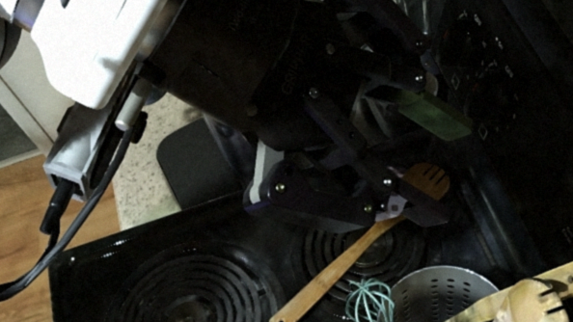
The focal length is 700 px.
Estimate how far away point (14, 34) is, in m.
0.392
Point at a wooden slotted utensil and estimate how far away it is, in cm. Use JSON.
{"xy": [529, 309], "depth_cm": 54.4}
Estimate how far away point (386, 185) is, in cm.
34.0
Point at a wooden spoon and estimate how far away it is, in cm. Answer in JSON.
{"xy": [327, 277], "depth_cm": 84.8}
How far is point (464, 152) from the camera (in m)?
0.893
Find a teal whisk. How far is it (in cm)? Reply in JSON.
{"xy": [391, 303], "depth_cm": 60.0}
